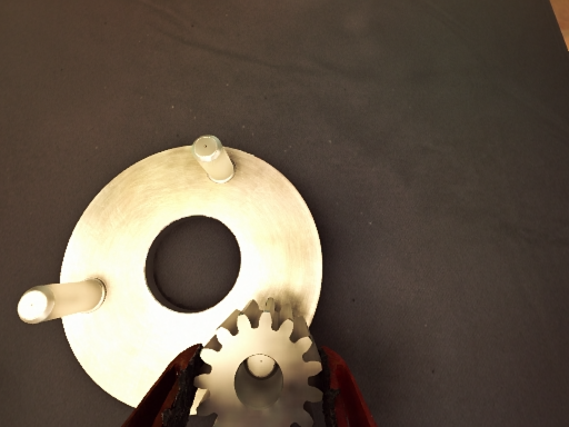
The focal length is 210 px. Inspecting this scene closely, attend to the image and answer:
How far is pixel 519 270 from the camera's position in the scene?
12.0 centimetres

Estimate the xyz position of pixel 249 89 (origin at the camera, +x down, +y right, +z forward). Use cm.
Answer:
(-8.5, -2.4, 14.6)

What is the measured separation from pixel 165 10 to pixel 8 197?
0.166 m

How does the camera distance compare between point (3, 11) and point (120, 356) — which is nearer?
point (120, 356)

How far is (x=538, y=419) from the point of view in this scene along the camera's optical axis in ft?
0.343

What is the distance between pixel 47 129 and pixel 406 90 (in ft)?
0.788

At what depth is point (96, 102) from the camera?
14.4 centimetres

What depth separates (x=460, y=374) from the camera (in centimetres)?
10.9

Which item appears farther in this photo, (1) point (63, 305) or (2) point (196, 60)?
(2) point (196, 60)

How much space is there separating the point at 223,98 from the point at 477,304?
196mm

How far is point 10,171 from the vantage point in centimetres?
13.3

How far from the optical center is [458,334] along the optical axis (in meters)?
0.113

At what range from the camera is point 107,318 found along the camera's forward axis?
4.20 inches

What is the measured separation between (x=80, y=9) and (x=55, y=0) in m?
0.023

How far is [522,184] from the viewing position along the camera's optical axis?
132 mm

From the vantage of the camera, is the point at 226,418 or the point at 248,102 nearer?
the point at 226,418

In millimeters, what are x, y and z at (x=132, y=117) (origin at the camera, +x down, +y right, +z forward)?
(-64, -100, 141)

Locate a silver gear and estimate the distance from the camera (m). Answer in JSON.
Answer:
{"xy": [277, 404], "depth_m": 0.067}
